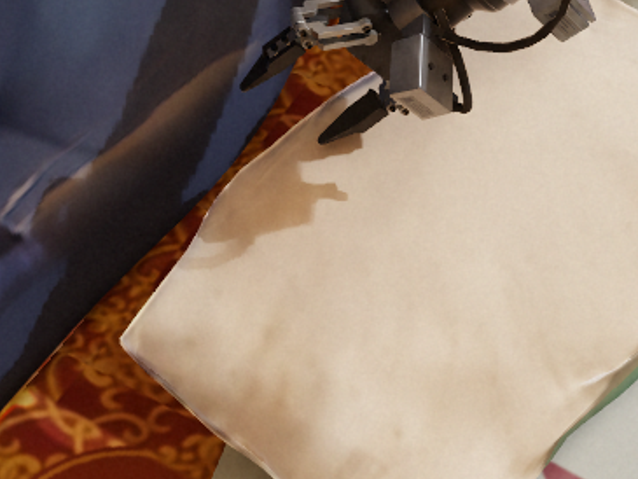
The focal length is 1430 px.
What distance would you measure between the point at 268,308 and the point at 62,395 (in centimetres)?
23.0

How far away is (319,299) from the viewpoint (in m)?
1.079

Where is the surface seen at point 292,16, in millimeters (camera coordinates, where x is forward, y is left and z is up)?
(1041, 19, 160)

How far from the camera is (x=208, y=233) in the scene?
1116 millimetres

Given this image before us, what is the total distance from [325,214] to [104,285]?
9.67 inches

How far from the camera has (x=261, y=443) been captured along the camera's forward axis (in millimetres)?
1063

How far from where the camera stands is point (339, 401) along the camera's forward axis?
1.063 metres

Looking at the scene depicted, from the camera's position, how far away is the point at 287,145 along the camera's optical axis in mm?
1164

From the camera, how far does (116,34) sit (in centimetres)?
116.5

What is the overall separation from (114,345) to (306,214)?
0.226 metres

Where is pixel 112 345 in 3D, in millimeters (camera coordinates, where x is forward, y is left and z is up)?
(1224, 178, -91)

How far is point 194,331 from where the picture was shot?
1.066 m

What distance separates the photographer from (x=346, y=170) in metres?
1.146

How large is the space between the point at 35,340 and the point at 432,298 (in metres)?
0.353

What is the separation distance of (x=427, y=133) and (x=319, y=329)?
202 mm

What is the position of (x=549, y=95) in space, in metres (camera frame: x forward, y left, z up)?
(1.206, -0.190, 0.119)

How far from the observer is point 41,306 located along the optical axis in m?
1.206
